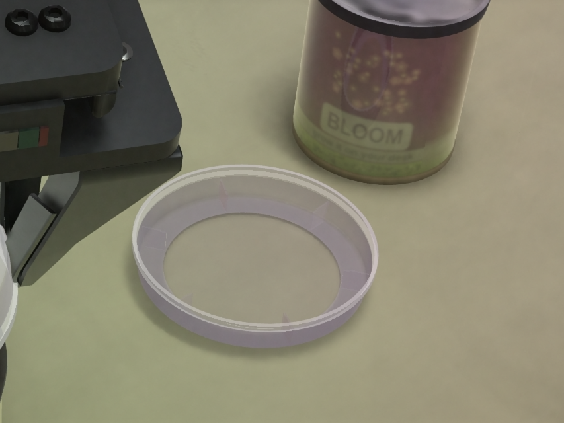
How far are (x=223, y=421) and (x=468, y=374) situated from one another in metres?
0.074

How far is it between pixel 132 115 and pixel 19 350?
0.162 meters

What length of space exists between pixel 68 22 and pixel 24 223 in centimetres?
6.7

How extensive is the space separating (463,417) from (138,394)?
0.295ft

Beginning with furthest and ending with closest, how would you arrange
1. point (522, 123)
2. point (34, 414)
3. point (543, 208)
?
point (522, 123) → point (543, 208) → point (34, 414)

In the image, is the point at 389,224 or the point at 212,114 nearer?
the point at 389,224

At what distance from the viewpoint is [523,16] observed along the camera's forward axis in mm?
619

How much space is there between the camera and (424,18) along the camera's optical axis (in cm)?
49.5

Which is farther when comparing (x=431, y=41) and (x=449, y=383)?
(x=431, y=41)

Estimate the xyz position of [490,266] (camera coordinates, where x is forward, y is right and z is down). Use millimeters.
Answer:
(504, 65, 17)

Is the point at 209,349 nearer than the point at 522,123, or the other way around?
the point at 209,349

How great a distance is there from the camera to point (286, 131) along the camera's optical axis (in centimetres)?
54.6

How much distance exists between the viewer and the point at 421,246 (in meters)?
0.507

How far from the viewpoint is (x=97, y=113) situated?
0.295 m

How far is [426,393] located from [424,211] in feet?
0.266

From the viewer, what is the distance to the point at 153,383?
1.474 ft

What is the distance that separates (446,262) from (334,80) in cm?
6.7

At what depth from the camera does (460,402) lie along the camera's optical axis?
0.457 metres

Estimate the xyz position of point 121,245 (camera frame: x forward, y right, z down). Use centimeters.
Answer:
(49.2, -4.8, 1.0)

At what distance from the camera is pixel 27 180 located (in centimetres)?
36.7

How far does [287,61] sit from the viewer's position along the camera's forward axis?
1.896 ft

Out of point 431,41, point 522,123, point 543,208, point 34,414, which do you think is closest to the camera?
point 34,414

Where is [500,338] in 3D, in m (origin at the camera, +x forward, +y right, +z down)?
(0.479, 0.064, 0.037)
